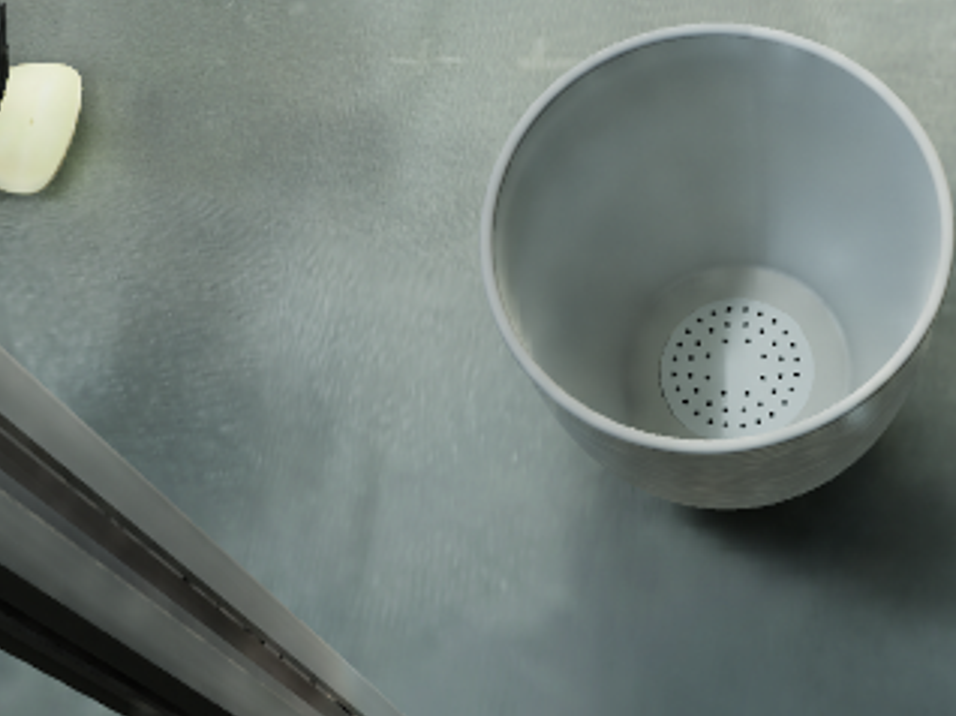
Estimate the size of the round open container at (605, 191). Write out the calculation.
Actual size ≈ 13.0 cm
Opposite edges: (634, 486), (785, 33)
Size in the image = √((785 - 634)² + (486 - 33)²) = 478 px
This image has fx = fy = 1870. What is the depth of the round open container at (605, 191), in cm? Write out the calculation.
Depth = focal length × actual size / size in the image = 1870 × 13.0 / 478 = 50.9 cm
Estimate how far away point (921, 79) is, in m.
0.632
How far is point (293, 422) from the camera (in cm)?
59.1
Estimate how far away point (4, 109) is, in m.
0.638
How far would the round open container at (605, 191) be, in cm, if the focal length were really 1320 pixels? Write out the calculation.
Depth = focal length × actual size / size in the image = 1320 × 13.0 / 478 = 35.9 cm
